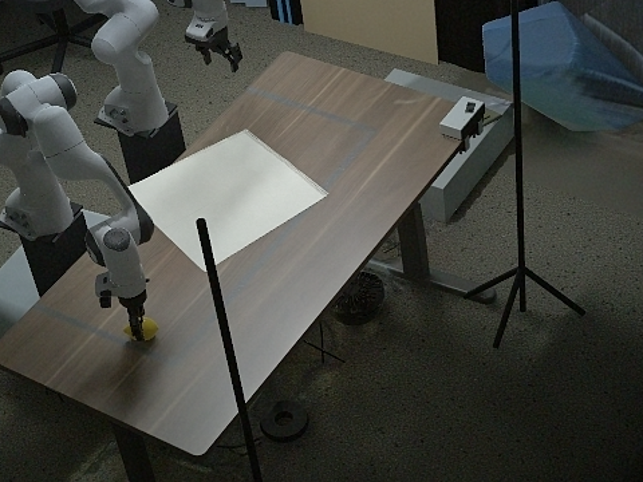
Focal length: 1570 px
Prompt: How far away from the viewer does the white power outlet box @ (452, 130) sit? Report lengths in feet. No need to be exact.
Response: 15 ft

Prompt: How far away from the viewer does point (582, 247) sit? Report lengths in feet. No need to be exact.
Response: 18 ft

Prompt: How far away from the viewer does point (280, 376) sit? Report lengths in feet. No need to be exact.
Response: 17 ft

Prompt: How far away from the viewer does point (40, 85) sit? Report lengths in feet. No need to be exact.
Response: 13 ft

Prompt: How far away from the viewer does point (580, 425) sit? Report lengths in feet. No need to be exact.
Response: 16 ft

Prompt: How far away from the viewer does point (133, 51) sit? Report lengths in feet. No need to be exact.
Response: 15 ft

